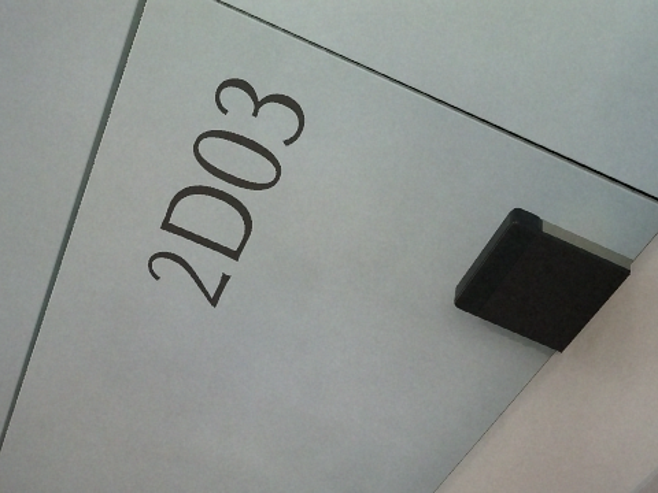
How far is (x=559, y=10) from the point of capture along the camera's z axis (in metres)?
0.35

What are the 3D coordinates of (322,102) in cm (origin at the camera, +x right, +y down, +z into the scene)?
(-0.2, -5.5, 39.3)

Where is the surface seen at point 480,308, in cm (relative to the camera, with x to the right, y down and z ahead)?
(6.4, 2.6, 43.5)

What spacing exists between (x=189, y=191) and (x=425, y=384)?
0.476ft

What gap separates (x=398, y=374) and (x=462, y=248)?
0.275 feet

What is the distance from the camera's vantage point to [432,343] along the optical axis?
1.529 ft

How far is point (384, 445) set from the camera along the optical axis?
20.38 inches

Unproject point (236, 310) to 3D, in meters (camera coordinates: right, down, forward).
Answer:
(-0.042, 0.029, 0.473)

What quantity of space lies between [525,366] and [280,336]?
0.11 meters

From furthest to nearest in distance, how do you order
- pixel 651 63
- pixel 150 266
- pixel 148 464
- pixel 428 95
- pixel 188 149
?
pixel 148 464, pixel 150 266, pixel 188 149, pixel 428 95, pixel 651 63

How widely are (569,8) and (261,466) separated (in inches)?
11.81

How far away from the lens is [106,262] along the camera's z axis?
1.533ft

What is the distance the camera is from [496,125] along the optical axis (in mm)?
387

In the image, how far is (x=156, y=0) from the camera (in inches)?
14.85

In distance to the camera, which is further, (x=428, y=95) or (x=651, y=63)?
(x=428, y=95)

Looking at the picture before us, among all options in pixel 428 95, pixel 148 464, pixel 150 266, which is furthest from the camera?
pixel 148 464

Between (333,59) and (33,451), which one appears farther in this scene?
(33,451)

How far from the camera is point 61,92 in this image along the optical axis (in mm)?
410

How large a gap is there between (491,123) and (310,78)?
2.77 inches

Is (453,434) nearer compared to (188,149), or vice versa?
(188,149)

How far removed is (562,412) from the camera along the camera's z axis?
418 mm

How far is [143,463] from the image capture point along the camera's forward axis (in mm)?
561

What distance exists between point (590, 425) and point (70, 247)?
23.7cm
